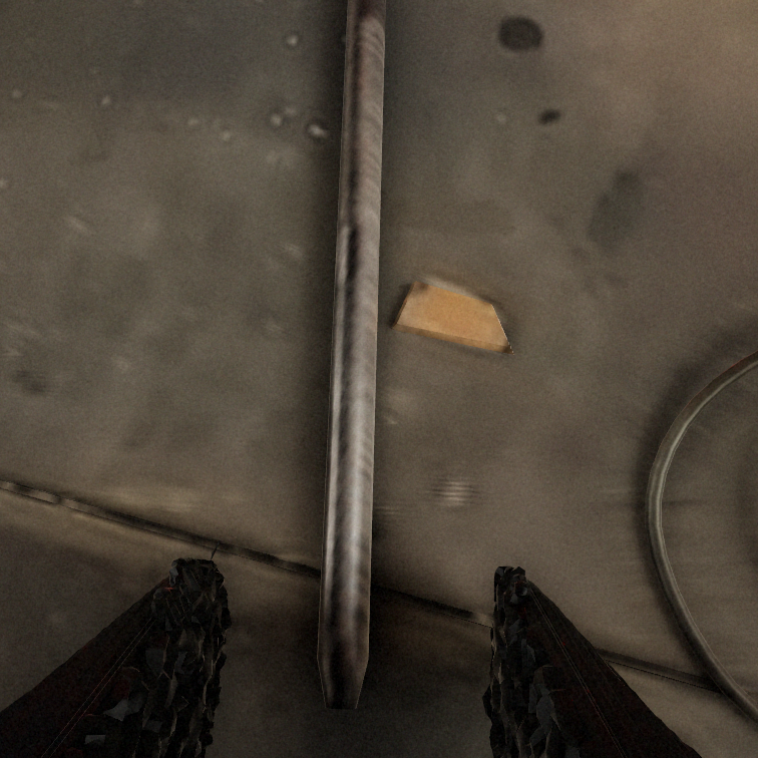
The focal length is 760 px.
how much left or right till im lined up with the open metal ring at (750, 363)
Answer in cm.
I'd say 5.5 centimeters right.
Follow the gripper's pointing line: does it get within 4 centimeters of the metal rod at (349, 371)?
yes
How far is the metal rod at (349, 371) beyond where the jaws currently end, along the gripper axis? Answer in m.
0.024 meters forward.
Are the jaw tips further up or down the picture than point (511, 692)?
The jaw tips are further up in the picture.
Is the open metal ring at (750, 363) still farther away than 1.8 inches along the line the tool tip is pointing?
no
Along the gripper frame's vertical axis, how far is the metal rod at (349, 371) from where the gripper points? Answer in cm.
You'd move 2.2 centimeters up.
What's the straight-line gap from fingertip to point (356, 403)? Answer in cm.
Distance is 2.7 centimeters.
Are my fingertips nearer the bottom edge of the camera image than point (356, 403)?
Yes.
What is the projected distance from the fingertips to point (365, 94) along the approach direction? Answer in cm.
Point (365, 94) is 5.9 centimeters ahead.
